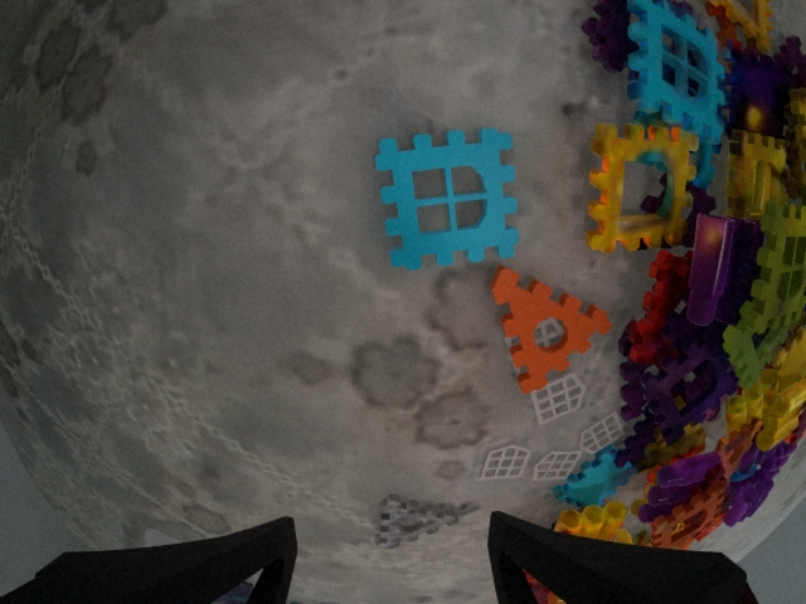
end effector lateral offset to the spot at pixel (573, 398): 3.4in to the right.
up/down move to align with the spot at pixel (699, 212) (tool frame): 4.4in up.
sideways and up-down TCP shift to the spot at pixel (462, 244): 1.0in to the right and 3.6in up.
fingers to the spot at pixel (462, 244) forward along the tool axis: 1.1in.
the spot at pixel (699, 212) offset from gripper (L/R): 5.2in to the right.
